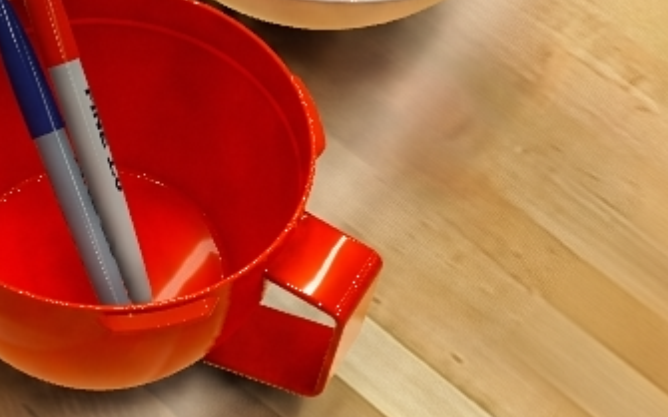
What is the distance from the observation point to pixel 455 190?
2.411ft

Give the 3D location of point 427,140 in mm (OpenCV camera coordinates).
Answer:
(36, -26, 748)

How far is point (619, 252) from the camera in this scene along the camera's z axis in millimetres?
728

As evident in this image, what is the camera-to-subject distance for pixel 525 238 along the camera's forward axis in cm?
72.6

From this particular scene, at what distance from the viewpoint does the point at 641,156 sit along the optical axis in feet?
2.485

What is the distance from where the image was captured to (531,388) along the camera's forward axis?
687 mm

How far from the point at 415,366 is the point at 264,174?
0.085m

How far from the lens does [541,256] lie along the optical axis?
72.2 centimetres

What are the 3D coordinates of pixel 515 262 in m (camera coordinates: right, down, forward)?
(0.066, 0.019, 0.719)

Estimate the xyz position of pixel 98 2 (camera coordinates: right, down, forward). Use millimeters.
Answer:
(-82, -71, 671)

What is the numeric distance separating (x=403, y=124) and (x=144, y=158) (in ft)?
0.345

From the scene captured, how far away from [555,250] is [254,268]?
161 millimetres

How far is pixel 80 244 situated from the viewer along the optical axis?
0.651 meters

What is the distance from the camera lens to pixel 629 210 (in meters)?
0.741

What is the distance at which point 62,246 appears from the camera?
27.09 inches
